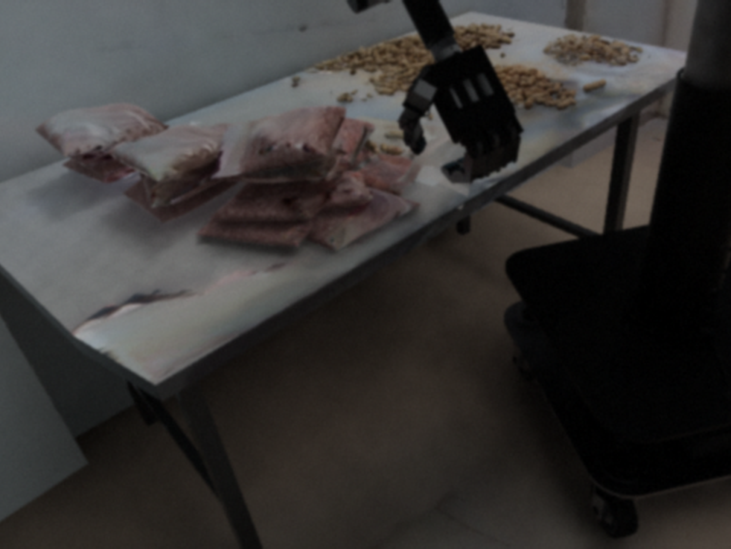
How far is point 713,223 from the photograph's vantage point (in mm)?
1175

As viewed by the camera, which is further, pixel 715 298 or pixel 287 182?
pixel 715 298

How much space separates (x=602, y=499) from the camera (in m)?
1.357

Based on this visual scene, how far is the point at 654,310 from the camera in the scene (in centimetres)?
134.2

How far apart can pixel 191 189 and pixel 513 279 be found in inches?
32.20

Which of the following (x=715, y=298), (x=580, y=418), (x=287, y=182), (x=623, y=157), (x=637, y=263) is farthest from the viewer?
(x=623, y=157)

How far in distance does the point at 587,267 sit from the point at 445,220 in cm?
60.4

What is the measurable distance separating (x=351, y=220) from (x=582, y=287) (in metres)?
0.698

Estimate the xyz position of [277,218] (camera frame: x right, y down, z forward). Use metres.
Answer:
(-0.147, -0.093, 1.063)

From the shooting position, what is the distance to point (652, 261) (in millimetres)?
1295

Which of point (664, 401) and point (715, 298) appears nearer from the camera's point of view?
point (664, 401)

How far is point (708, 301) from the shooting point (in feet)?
4.245

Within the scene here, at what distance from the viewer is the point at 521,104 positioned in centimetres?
142.0

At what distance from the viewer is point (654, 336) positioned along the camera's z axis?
1353 millimetres

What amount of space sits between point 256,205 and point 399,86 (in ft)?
2.309

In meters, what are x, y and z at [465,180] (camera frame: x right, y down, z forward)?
(0.160, -0.150, 1.022)

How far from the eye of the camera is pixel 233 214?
1.089m

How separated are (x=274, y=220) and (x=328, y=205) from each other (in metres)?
0.094

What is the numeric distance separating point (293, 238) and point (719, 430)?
3.098 feet

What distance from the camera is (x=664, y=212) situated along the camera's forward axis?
1.219 meters

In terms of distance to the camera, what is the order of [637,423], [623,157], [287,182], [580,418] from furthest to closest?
1. [623,157]
2. [580,418]
3. [637,423]
4. [287,182]

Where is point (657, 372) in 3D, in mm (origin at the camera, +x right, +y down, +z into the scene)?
(583, 197, 1278)

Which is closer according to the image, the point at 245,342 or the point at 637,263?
the point at 245,342
